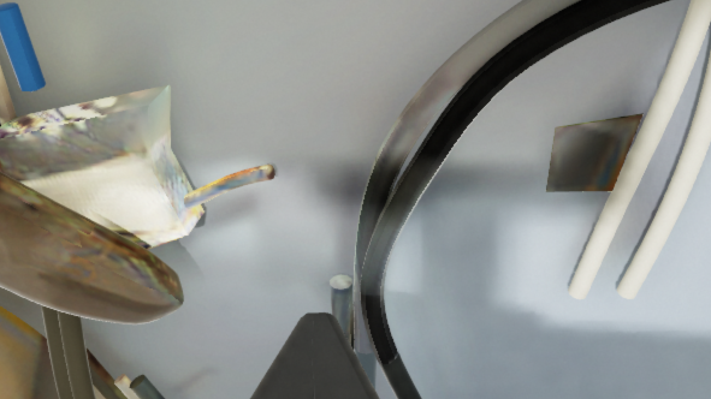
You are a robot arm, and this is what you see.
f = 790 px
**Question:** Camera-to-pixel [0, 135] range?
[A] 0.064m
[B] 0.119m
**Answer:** B

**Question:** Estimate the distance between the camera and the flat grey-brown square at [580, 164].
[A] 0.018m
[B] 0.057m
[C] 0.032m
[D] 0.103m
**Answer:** D

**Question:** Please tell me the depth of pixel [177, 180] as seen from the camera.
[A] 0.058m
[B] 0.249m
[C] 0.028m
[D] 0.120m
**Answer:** D

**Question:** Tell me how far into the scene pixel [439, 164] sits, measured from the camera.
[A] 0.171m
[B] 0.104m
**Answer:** B

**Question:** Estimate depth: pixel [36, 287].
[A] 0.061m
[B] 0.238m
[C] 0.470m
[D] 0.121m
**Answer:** D

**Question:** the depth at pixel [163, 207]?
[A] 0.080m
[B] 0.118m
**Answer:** B

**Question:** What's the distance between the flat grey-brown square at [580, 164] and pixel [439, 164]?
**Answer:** 0.018m

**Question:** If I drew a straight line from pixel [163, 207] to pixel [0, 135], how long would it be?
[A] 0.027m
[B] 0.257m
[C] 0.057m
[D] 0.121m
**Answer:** A

